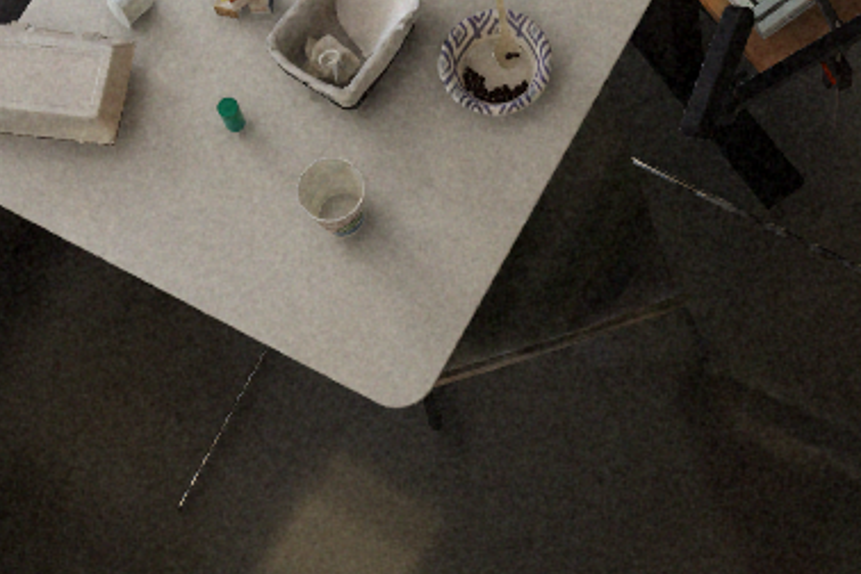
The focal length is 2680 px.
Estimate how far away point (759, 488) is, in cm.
412.7
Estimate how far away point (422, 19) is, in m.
3.662
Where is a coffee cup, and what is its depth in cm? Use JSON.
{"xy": [340, 208], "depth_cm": 355.8}
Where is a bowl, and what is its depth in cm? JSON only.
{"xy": [468, 46], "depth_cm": 363.3}
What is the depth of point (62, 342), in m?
4.284
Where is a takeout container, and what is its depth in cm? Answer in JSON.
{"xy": [37, 96], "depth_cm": 356.9}
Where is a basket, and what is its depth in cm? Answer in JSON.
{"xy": [315, 14], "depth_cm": 364.4}
